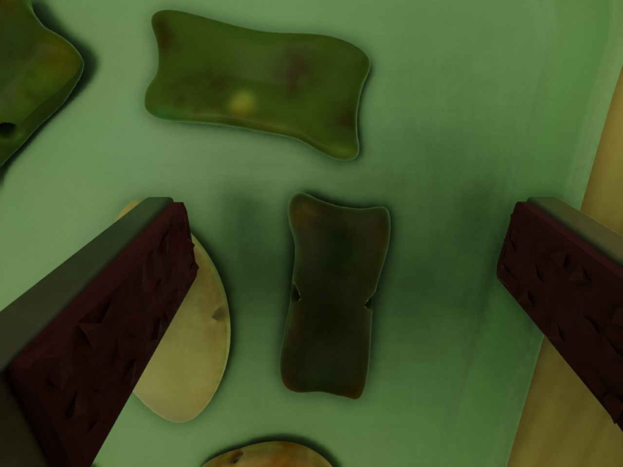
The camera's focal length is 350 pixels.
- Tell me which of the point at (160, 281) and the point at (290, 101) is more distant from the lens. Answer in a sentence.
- Of the two, the point at (160, 281) and the point at (290, 101), the farther is the point at (290, 101).
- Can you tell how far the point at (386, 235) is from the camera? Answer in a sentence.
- Along the camera's viewing axis, the point at (386, 235) is 89 millimetres out.
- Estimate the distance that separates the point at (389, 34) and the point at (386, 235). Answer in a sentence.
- The Euclidean distance from the point at (389, 34) to the point at (386, 235) measures 53 millimetres.
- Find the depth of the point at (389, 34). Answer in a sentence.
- From where the picture was taken, the point at (389, 34) is about 92 millimetres away.
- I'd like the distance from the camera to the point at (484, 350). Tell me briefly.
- The camera depth at the point at (484, 350) is 101 millimetres.
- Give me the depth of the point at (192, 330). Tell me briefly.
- The camera depth at the point at (192, 330) is 95 millimetres.
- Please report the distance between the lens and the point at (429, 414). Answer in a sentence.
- The distance from the camera to the point at (429, 414) is 108 millimetres.
